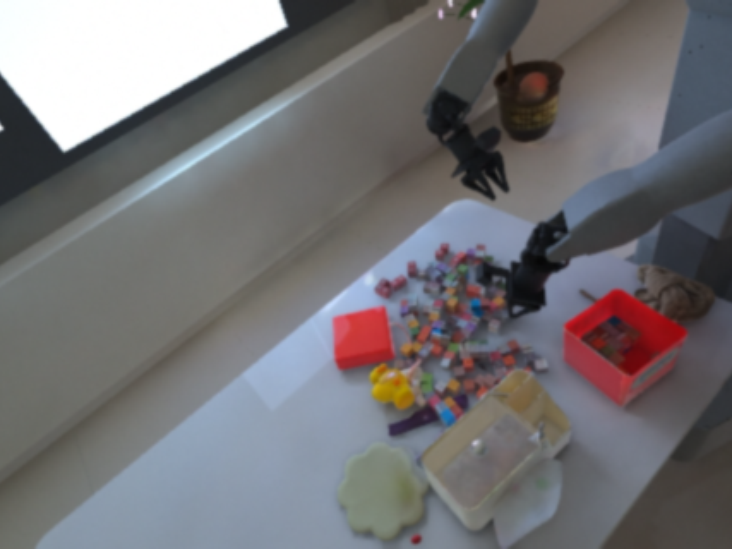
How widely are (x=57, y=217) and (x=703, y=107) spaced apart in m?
1.88

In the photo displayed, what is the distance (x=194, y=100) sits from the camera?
174.7cm

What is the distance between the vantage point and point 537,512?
700mm

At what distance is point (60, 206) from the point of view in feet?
5.24

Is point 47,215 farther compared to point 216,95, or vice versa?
point 216,95

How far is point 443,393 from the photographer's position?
932 mm

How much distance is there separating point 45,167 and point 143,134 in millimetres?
350

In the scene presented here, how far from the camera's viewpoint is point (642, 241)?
134.7 cm

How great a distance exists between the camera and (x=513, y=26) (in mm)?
978

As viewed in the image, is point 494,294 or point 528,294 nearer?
point 528,294

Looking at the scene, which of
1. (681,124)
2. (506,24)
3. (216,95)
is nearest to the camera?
(681,124)

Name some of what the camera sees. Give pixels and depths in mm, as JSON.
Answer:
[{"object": "pale green scalloped disc", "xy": [384, 493], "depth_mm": 832}, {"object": "white sheet", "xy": [520, 501], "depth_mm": 720}, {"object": "cream divided caddy", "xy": [535, 402], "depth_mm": 807}, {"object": "container", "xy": [477, 462], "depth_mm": 746}, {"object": "red plastic box lid", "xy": [372, 325], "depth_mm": 1066}]

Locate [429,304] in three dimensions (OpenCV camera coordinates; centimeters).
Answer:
(14.9, 7.1, 108.7)

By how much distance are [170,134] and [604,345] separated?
64.27 inches

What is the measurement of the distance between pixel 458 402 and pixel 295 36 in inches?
65.78

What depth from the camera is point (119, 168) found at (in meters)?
1.67

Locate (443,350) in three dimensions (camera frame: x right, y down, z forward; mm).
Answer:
(168, 167, 1003)

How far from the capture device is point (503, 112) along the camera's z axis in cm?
231.0
